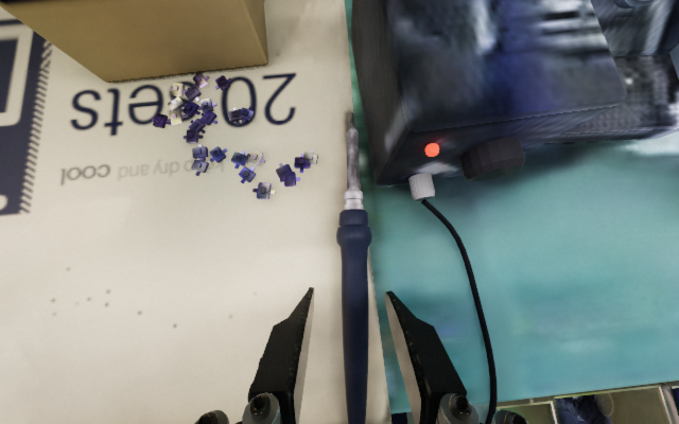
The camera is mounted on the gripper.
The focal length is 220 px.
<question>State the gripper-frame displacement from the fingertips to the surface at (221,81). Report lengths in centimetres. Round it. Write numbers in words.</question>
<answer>left by nine centimetres; up by thirteen centimetres; forward by eight centimetres</answer>
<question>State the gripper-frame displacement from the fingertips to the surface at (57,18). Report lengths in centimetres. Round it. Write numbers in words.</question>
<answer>left by sixteen centimetres; up by fifteen centimetres; forward by four centimetres</answer>
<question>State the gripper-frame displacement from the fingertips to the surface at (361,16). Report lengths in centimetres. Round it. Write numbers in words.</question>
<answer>right by one centimetre; up by fifteen centimetres; forward by five centimetres</answer>
